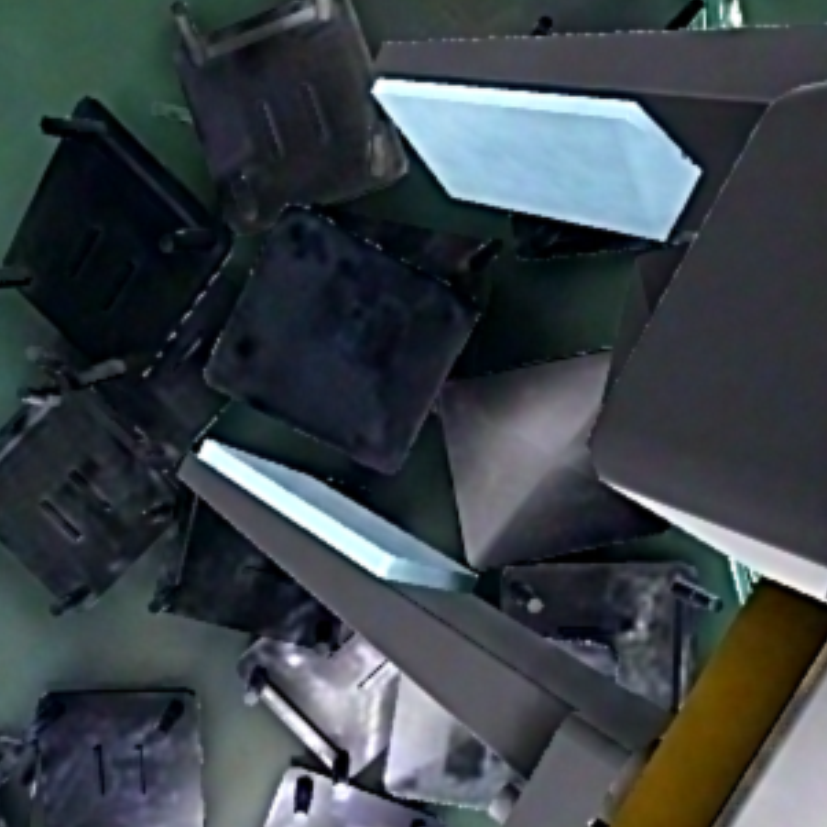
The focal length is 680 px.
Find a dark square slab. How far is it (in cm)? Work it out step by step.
Location: (325, 336)
Opposite edges: (242, 288), (439, 389)
Size in the image = √((439 − 242)² + (389 − 288)²) = 221 px
Physical size ≈ 4.4 cm
Depth = focal length × physical size / size in the image = 680 × 4.4 / 221 = 13.5 cm
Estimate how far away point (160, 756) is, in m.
0.17
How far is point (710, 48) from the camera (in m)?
0.07
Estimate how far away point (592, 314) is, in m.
0.15
